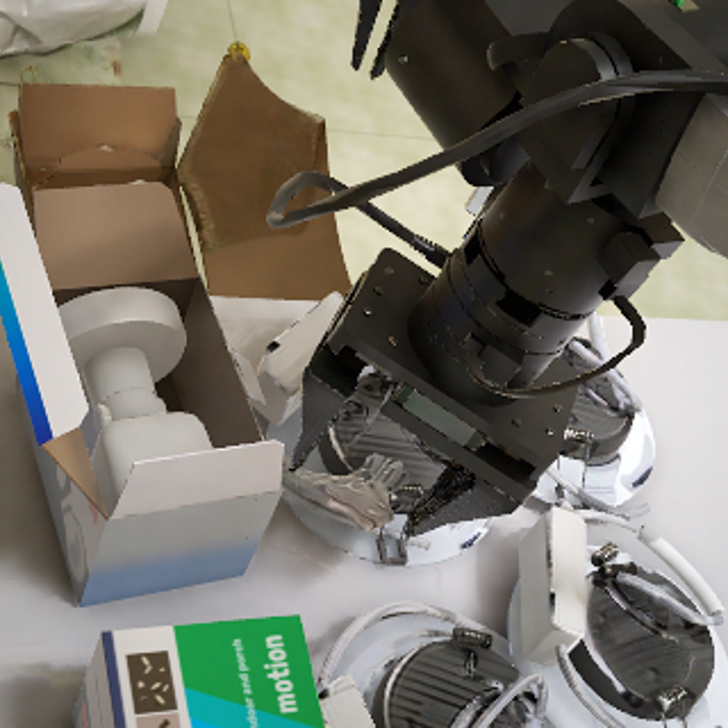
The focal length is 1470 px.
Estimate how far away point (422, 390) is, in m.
0.58
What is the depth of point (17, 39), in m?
1.59
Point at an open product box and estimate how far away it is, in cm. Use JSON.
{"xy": [189, 515], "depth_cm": 60.2}
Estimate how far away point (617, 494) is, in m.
0.76
